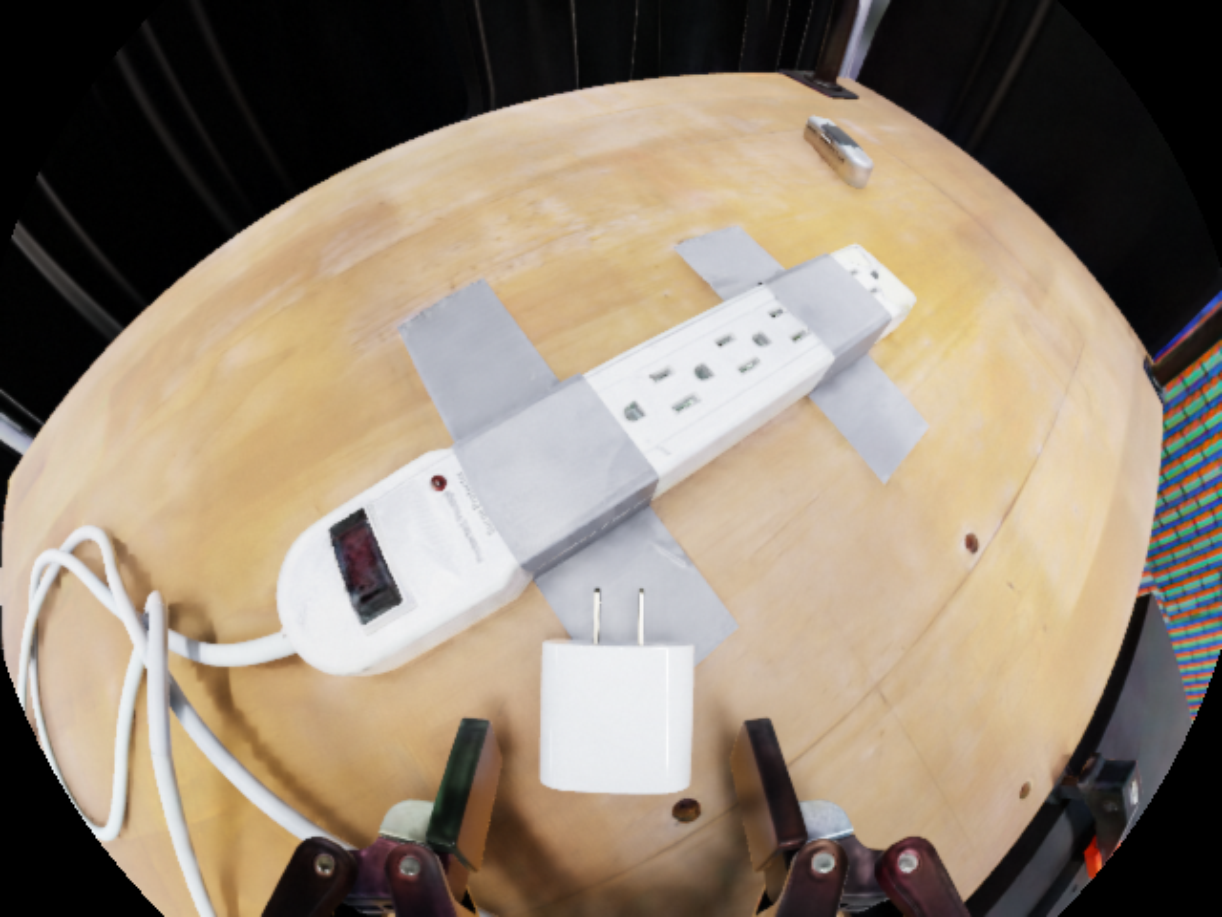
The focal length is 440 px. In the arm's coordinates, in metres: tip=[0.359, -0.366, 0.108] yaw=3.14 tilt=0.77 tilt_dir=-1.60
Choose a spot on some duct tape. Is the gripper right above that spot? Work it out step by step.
Duct tape: pixel (535, 495)
Where the gripper would land: (613, 713)
Offset right in the image ≈ -0.022 m
Offset up in the image ≈ 0.064 m
Image right, in the arm's axes = (cos(yaw), sin(yaw)) = (cos(3.14), sin(3.14)) = (-1.000, 0.002)
Image up, in the arm's axes = (-sin(yaw), cos(yaw)) = (-0.002, -1.000)
Move = offset right × image right + offset up × image up = -0.022 × (-1.000, 0.002) + 0.064 × (-0.002, -1.000) = (0.022, -0.064) m
Goal = tip + move = (0.359, -0.366) + (0.022, -0.064) = (0.381, -0.430) m
Length of the move = √(0.022² + (-0.064)²) = 0.068 m
Lined up (within 0.02 m)? 0.068 ≥ 0.02, so no
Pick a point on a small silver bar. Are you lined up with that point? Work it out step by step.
Small silver bar: pixel (825, 140)
Where the gripper would land: (613, 713)
Offset right in the image ≈ 0.167 m
Offset up in the image ≈ 0.351 m
Image right, in the arm's axes = (cos(yaw), sin(yaw)) = (cos(3.14), sin(3.14)) = (-1.000, 0.002)
Image up, in the arm's axes = (-sin(yaw), cos(yaw)) = (-0.002, -1.000)
Move = offset right × image right + offset up × image up = 0.167 × (-1.000, 0.002) + 0.351 × (-0.002, -1.000) = (-0.168, -0.351) m
Goal = tip + move = (0.359, -0.366) + (-0.168, -0.351) = (0.191, -0.717) m
Length of the move = √((-0.168)² + (-0.351)²) = 0.389 m
Lined up (within 0.02 m)? 0.389 ≥ 0.02, so no
